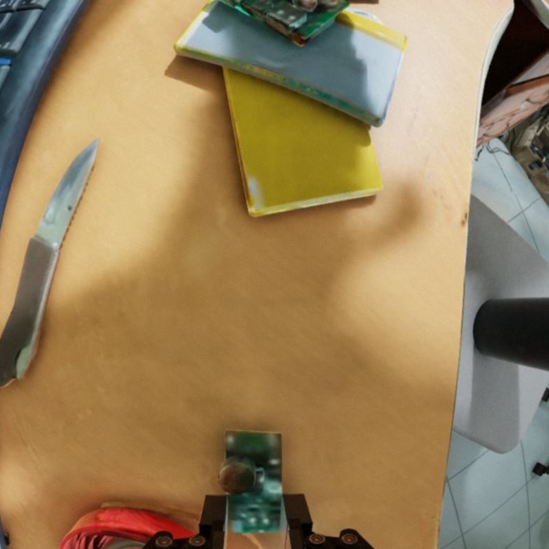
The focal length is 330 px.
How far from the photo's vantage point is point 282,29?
11.2 centimetres

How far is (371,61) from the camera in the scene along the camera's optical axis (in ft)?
0.403

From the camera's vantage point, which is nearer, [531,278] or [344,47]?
[344,47]

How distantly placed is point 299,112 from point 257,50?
0.114ft

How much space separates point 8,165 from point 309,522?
0.646 feet

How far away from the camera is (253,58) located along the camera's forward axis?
12.2cm

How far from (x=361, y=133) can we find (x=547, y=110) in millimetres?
1569

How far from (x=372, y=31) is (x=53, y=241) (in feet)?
0.579

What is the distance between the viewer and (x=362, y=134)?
0.131 metres

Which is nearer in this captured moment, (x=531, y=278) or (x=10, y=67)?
(x=10, y=67)

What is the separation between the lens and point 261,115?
128 mm

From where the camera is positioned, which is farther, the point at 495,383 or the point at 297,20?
the point at 495,383

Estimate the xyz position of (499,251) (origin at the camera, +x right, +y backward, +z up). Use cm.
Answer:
(50.5, -62.6, 4.9)

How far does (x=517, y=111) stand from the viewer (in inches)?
20.54

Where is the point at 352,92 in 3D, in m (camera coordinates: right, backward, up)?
(0.034, -0.122, 0.075)

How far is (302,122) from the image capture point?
130 millimetres

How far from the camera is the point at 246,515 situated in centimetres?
10.2
